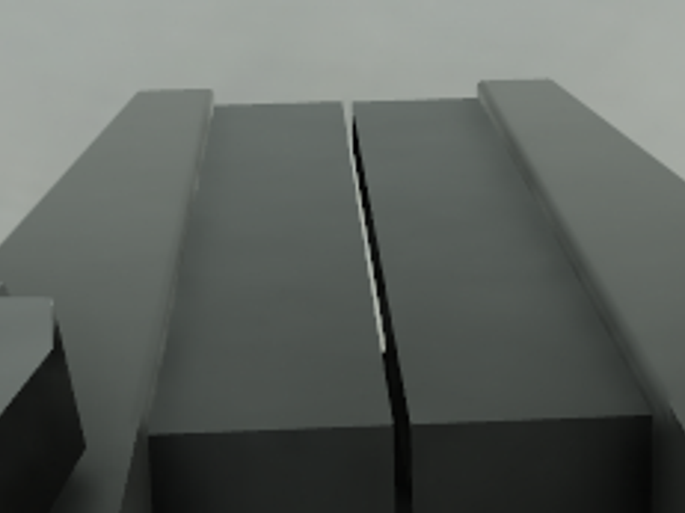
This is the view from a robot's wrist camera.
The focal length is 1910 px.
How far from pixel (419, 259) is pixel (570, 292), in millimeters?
8 millimeters
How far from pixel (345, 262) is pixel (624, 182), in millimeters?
16 millimeters
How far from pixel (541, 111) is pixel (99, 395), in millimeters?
49 millimeters
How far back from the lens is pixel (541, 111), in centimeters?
10.3 centimeters
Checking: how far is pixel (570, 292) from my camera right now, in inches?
2.8 inches
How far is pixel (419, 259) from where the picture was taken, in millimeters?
78 millimeters
